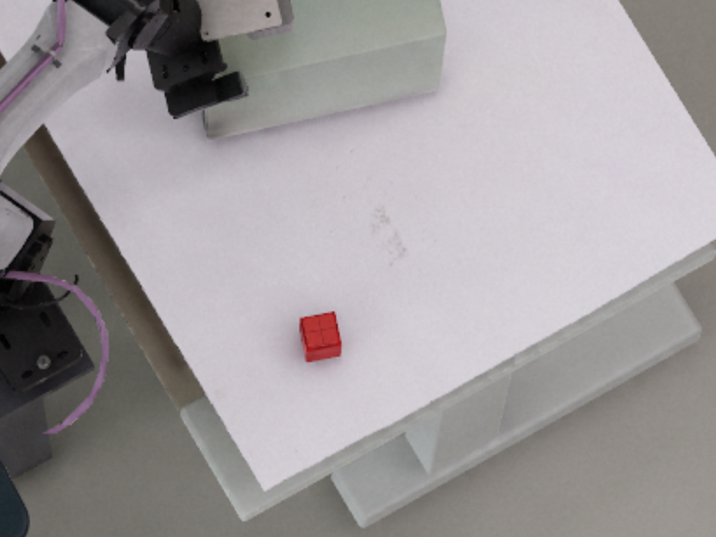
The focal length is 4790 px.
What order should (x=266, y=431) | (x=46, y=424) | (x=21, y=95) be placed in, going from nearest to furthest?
1. (x=21, y=95)
2. (x=266, y=431)
3. (x=46, y=424)

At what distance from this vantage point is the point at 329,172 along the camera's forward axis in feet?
13.889

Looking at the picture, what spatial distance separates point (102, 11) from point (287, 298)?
0.432m

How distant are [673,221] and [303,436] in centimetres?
38.1

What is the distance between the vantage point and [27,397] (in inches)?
164.17

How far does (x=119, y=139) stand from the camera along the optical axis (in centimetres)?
423.7

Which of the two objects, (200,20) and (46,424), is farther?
(46,424)

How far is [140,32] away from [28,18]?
408mm

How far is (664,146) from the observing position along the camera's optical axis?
424.8 centimetres

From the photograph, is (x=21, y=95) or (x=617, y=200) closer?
(x=21, y=95)

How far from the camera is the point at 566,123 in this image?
4.251 m

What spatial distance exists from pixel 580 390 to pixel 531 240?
551mm

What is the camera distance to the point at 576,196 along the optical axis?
423.3 cm

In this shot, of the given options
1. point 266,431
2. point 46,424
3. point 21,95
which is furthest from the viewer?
point 46,424

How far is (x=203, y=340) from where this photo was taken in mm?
4189

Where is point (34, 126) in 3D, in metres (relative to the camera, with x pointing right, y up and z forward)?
(-0.258, 0.113, 3.817)

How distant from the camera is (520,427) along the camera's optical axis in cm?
473.7

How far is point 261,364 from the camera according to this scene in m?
4.185

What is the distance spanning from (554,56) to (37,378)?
548 mm

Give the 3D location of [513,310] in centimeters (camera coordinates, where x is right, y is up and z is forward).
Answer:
(13.7, -3.7, 420.4)

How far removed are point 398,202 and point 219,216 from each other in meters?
0.158

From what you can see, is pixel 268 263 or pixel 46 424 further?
pixel 46 424

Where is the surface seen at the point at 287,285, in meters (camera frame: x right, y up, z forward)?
(-0.061, -0.015, 4.204)
